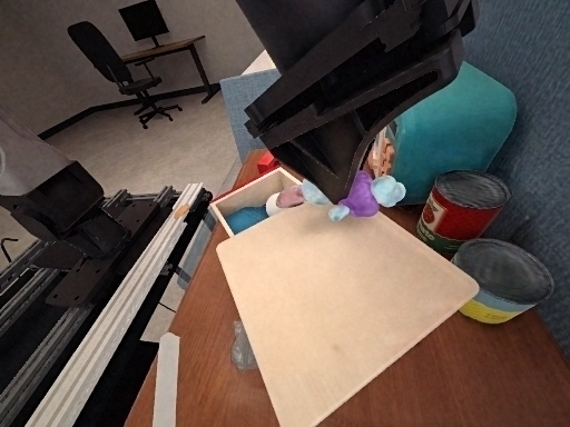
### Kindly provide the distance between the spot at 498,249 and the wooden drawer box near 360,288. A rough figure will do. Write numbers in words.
six inches

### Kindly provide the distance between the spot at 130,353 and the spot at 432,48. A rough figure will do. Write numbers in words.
sixteen inches

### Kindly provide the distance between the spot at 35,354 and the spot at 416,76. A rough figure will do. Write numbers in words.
eighteen inches

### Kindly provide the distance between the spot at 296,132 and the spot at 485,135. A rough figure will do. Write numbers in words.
nine inches

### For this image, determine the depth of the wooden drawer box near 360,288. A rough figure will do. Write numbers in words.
six inches

